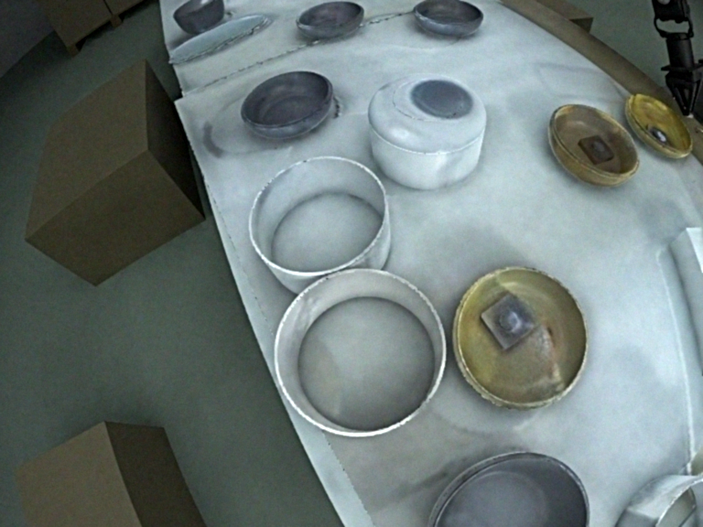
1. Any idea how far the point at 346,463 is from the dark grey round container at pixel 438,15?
approximately 810 millimetres
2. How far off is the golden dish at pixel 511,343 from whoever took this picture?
approximately 311 millimetres
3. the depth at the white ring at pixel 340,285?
approximately 331 millimetres
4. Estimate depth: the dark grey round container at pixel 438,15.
approximately 610 millimetres
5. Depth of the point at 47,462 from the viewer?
approximately 456 millimetres
